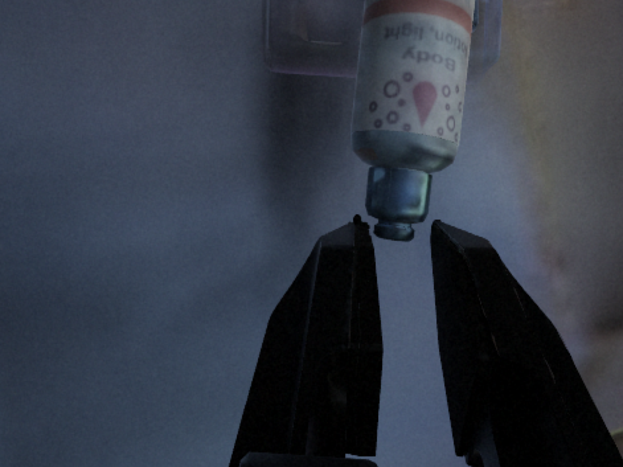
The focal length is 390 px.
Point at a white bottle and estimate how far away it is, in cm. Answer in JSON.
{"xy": [413, 12], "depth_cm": 9.2}
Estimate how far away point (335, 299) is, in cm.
6.4
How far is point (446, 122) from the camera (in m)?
0.094
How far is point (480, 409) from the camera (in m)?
0.061
